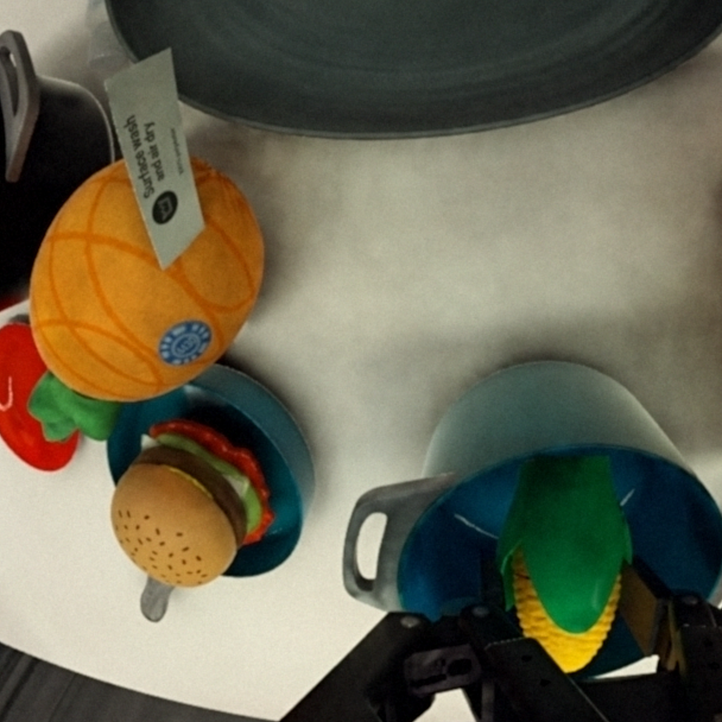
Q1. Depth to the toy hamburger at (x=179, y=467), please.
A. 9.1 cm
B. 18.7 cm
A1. B.

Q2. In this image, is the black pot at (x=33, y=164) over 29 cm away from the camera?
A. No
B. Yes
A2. A.

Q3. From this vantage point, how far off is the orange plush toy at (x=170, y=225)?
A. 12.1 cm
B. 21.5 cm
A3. A.

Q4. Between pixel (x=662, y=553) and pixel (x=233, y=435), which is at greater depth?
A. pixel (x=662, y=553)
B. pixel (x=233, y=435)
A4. B.

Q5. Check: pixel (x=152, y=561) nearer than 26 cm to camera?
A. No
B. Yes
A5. B.

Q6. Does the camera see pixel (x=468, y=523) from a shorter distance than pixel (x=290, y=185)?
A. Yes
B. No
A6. B.

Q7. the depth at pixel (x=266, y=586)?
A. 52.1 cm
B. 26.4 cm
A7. B.

